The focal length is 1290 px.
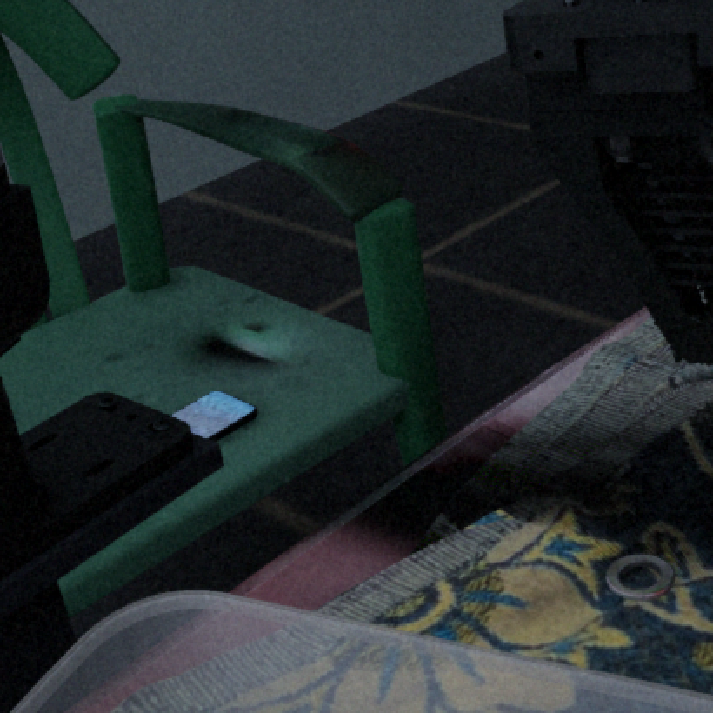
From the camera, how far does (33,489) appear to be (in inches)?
20.97

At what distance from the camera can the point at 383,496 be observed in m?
0.559

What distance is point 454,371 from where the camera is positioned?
2.157 metres

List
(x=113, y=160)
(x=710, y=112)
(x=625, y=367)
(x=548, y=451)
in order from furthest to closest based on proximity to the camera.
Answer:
(x=113, y=160) → (x=625, y=367) → (x=548, y=451) → (x=710, y=112)

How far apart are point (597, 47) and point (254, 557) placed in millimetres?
1560

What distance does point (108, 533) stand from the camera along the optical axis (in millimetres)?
543

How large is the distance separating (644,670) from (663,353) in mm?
213

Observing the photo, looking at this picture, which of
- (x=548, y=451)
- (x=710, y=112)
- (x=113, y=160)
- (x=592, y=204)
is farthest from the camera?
(x=113, y=160)

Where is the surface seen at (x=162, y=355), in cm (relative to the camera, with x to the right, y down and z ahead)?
(-21.3, -0.1, 142.4)

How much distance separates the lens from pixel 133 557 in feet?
3.706

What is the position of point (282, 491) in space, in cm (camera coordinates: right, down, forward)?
(-10.9, 20.0, 191.8)

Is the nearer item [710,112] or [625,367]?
[710,112]

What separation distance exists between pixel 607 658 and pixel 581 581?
0.040 meters

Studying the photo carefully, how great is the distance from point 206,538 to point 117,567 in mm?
725

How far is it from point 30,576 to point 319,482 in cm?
141.3

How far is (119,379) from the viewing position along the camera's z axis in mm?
1389

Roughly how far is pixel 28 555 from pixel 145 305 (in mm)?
1039

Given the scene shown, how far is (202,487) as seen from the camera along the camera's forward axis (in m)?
1.186

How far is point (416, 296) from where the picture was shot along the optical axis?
4.237ft

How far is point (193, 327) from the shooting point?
1474 millimetres

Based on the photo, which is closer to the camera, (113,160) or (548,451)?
(548,451)

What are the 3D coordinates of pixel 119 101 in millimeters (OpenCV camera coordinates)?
(-264, -284, 1442)

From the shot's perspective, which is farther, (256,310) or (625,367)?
(256,310)
